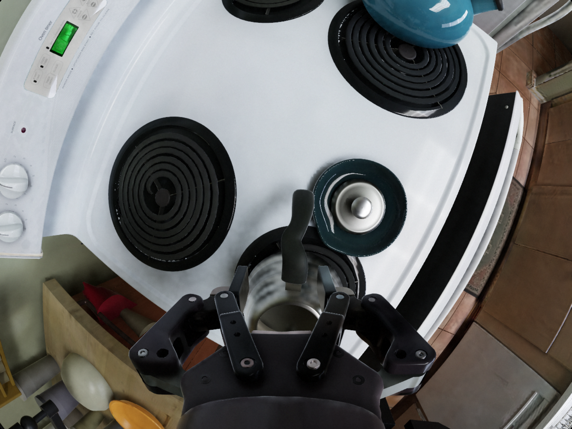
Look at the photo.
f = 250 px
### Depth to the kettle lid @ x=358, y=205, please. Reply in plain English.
The camera's distance to the kettle lid @ x=358, y=205 comes out to 29.5cm.

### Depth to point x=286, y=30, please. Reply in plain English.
The camera's distance to point x=286, y=30 comes out to 31.4cm.

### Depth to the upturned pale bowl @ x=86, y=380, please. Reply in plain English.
The camera's distance to the upturned pale bowl @ x=86, y=380 comes out to 36.6cm.

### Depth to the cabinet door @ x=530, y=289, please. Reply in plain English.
The camera's distance to the cabinet door @ x=530, y=289 comes out to 77.0cm.

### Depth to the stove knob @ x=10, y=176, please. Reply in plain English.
The camera's distance to the stove knob @ x=10, y=176 comes out to 17.3cm.

